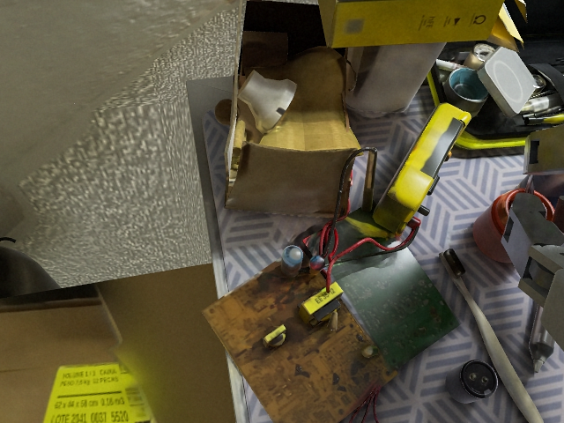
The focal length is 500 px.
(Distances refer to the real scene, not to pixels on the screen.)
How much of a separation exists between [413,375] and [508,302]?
5.41 inches

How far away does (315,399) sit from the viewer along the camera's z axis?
1.529ft

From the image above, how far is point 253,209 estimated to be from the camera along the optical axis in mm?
551

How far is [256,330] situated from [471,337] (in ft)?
0.725

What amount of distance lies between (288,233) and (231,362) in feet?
0.496

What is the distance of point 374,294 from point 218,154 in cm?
24.2

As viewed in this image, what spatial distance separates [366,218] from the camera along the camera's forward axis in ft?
1.826

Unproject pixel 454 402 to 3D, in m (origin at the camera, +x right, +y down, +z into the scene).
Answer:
(0.166, 0.184, 0.480)

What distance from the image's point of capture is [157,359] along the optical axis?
0.587 m

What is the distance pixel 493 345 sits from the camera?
49.7cm

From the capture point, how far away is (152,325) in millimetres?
623

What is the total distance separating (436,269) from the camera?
54.3 cm

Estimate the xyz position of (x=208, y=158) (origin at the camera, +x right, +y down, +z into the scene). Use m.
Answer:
(-0.087, -0.063, 0.584)

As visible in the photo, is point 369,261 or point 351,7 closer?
point 351,7

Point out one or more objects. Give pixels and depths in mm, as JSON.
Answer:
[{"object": "brown circuit board", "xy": [284, 324], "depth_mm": 497}, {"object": "green circuit board", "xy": [385, 312], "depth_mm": 508}, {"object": "white power bank", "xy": [497, 68], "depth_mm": 607}]

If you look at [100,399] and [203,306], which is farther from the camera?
[203,306]

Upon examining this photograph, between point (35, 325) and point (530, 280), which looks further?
point (35, 325)

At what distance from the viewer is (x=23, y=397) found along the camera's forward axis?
21.58 inches
